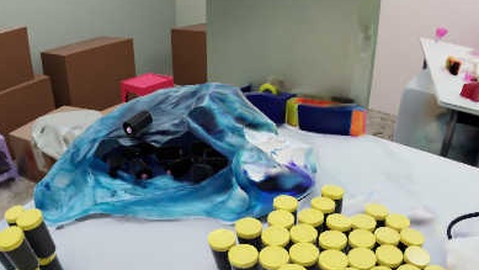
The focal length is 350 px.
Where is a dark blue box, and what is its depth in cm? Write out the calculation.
Location: (334, 117)
Endpoints: (285, 112), (365, 121)
Span in pixels = sqrt((365 - 285)^2 + (121 - 112)^2) = 81 px
Actual span: about 17.7 cm
Distance = focal length * actual span / span in pixels = 350 * 17.7 / 81 = 76.5 cm
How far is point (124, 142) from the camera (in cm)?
53.3
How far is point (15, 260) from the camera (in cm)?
27.9
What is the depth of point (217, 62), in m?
0.866
